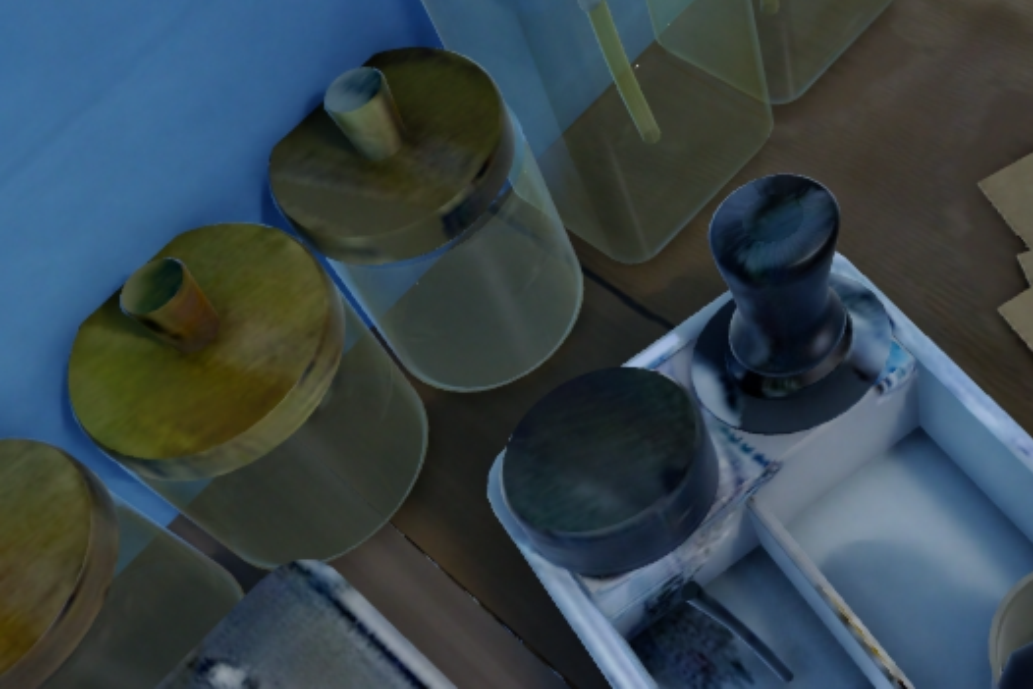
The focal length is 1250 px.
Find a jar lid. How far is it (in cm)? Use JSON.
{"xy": [240, 328], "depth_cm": 40.4}
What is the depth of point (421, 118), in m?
0.44
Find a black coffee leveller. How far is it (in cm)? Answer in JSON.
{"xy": [582, 493], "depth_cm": 37.4}
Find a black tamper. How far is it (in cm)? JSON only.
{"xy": [780, 242], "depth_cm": 34.4}
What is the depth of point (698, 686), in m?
0.42
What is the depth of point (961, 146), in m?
0.51
